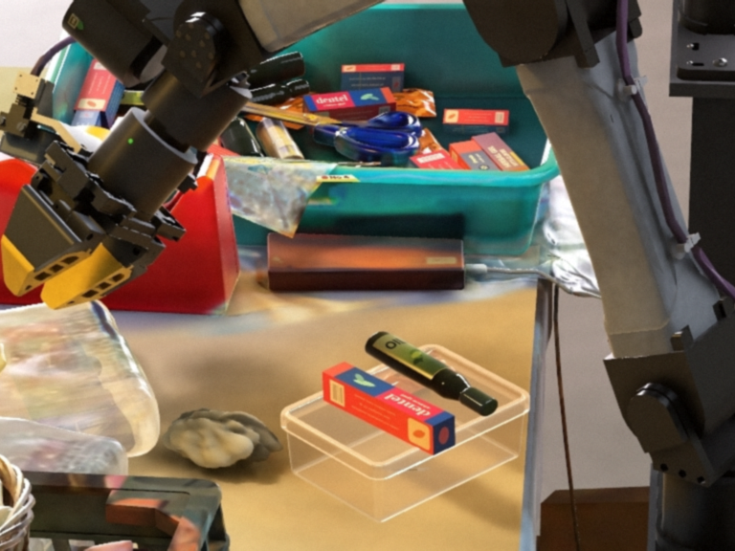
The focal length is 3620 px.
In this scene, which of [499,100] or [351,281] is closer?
[351,281]

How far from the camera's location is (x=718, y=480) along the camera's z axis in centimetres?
222.2

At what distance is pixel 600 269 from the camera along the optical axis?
2205 mm

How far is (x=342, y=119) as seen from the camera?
9.352ft

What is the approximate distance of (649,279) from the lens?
7.167 ft

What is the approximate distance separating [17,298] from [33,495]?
61.5 centimetres

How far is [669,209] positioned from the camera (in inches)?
85.56

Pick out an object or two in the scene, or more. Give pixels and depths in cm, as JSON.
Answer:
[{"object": "reddish-brown power bank", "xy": [325, 270], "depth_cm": 262.2}, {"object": "translucent plastic bag", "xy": [286, 185], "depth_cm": 263.0}]

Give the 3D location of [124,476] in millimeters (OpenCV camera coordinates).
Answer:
(-135, 112, 2007)

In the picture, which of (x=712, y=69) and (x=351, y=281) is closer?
(x=351, y=281)

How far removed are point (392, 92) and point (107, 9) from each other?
56.1cm

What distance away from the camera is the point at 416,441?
91.96 inches

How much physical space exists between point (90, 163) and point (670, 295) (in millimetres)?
422

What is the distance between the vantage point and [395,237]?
266.7cm

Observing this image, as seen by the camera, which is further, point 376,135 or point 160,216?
point 376,135

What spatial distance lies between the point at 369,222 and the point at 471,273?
0.088m

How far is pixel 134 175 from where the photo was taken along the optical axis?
93.04 inches

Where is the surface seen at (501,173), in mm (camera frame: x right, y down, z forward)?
(98, -74, 2626)
